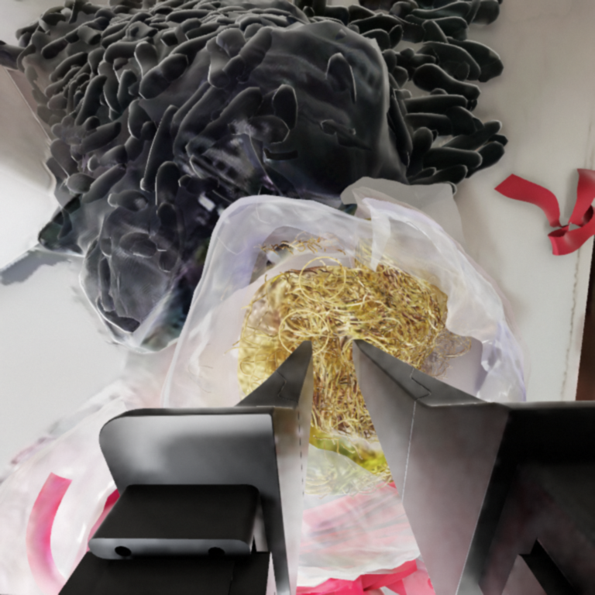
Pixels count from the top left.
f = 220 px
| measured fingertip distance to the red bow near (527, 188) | 252 millimeters |
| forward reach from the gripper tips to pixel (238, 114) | 66 millimeters |
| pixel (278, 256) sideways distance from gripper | left by 36 millimeters |
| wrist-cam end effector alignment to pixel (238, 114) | left by 55 millimeters; up by 124 millimeters |
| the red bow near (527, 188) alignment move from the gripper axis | right by 191 millimeters; up by 92 millimeters |
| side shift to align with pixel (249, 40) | left by 50 millimeters |
